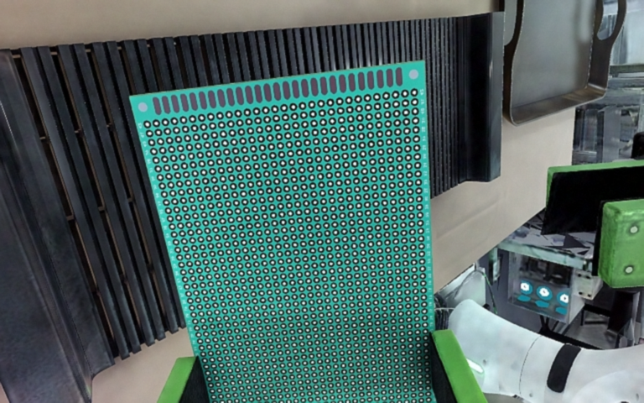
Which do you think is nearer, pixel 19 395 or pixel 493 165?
pixel 19 395

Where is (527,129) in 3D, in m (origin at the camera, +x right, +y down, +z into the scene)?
(0.311, -0.109, 0.647)

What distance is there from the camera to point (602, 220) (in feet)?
0.386

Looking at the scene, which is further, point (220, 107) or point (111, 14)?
point (111, 14)

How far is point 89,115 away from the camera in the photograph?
22.4cm

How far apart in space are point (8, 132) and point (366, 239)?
179mm

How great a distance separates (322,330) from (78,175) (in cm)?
16.1

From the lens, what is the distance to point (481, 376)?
73.3cm

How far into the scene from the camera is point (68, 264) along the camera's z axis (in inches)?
8.88

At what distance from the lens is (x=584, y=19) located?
71.9cm

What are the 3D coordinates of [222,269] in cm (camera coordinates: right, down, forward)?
(-3.1, 2.1, 13.2)

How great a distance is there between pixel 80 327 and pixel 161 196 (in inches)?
6.18

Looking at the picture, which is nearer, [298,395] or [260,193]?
[260,193]

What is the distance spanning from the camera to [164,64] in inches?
9.51

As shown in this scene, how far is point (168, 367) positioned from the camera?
12.03 inches

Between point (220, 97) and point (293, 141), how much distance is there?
0.023m

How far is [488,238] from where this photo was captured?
0.620 metres
